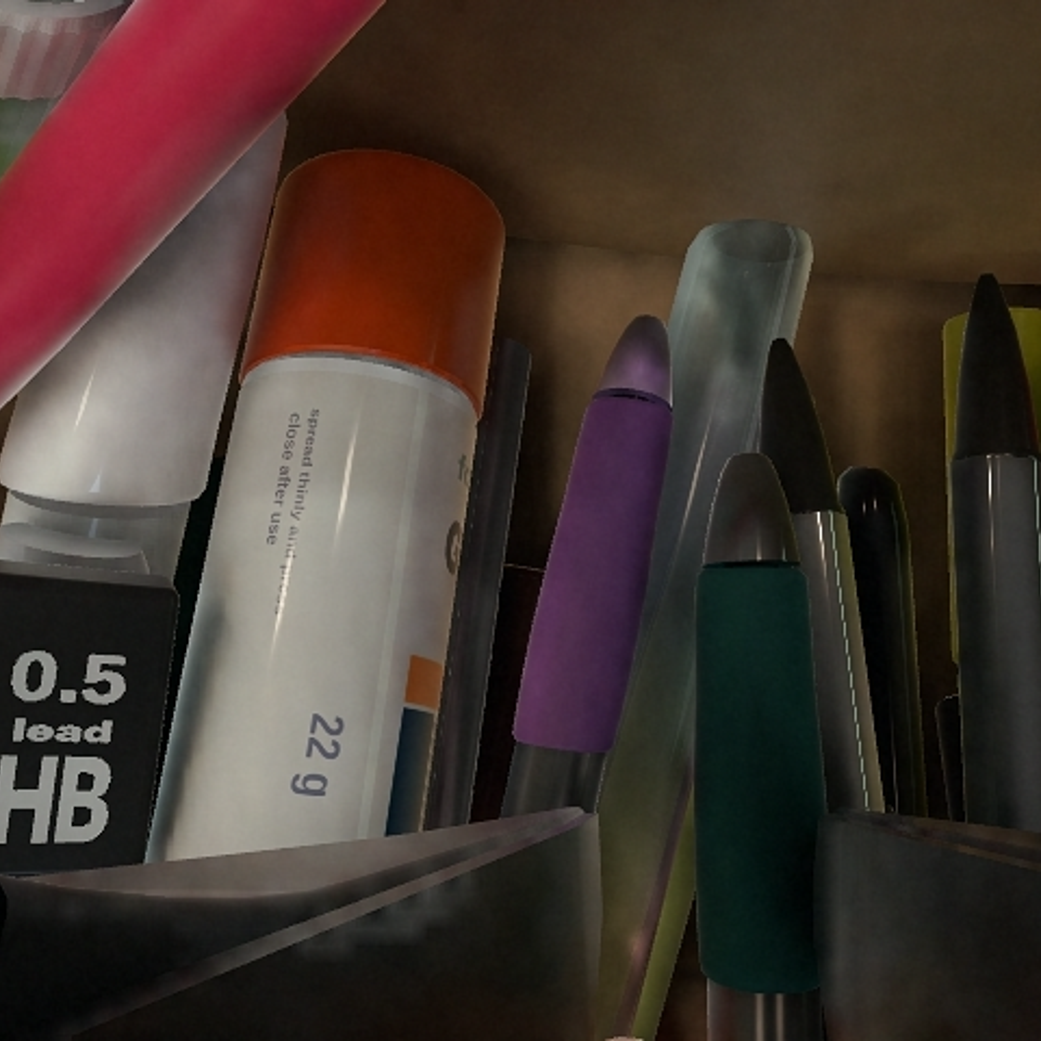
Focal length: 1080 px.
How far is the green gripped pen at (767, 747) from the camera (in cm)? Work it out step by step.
Physical size ~ 1.1 cm
Edges: (694, 747), (821, 747)
Size in pixels = 821 - 694 = 127 px
Distance from the camera = focal length * physical size / size in pixels = 1080 * 1.1 / 127 = 9.4 cm
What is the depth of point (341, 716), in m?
0.097
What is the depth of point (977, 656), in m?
0.095
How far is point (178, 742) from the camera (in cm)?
9.9
